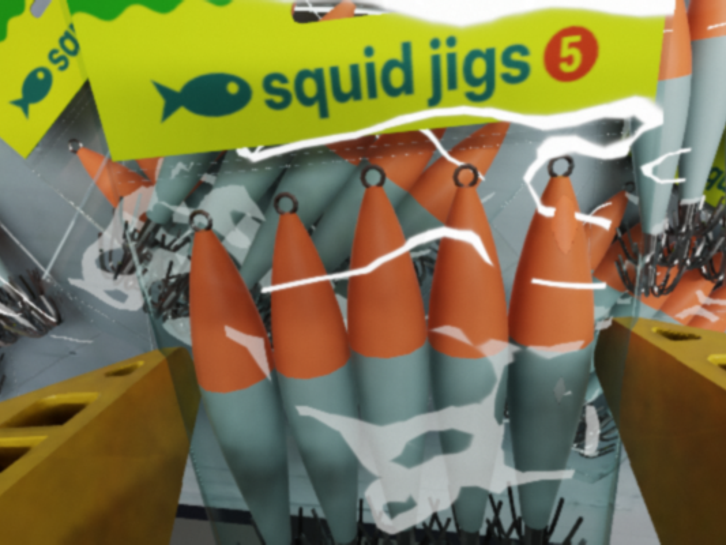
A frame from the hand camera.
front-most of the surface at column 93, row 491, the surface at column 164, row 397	surface at column 93, row 491
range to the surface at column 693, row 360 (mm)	69
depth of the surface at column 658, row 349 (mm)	75
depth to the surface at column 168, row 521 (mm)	88
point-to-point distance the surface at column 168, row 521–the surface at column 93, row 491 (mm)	25
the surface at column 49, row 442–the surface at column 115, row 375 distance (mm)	24
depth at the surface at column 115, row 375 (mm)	86
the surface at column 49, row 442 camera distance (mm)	63
